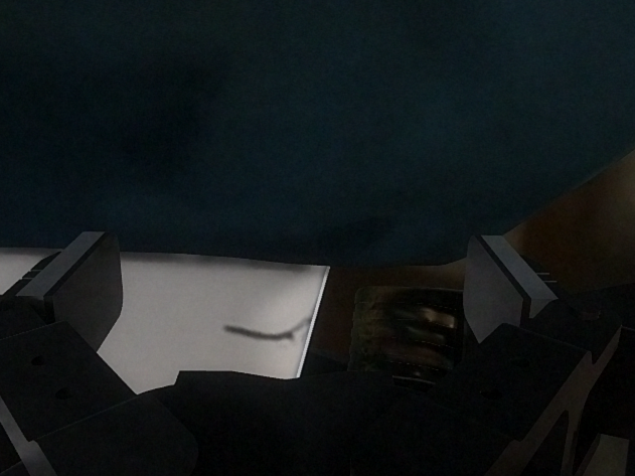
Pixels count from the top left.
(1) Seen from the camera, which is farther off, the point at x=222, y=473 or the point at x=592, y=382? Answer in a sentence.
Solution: It's the point at x=592, y=382.
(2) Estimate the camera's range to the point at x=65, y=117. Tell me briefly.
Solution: 14.4 cm.
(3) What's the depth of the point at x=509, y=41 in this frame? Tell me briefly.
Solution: About 10.5 cm.
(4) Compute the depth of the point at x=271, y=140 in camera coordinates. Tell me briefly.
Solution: Around 14.6 cm.
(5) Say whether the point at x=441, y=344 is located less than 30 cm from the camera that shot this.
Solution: no
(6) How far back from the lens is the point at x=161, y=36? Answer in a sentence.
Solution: The depth is 11.2 cm.
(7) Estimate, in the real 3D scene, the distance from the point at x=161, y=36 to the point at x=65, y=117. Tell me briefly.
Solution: Estimated: 4.6 cm.
